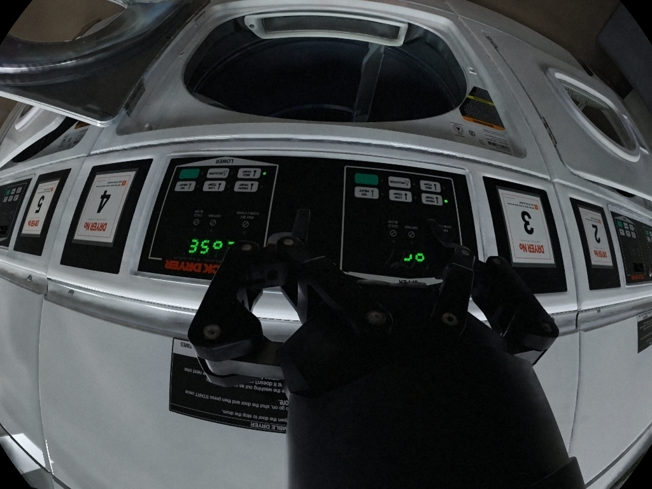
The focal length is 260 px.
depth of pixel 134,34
26.4 centimetres.
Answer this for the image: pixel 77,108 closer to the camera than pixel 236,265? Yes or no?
No.
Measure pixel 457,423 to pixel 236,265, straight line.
9.1 centimetres.
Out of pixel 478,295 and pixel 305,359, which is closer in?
Pixel 305,359.
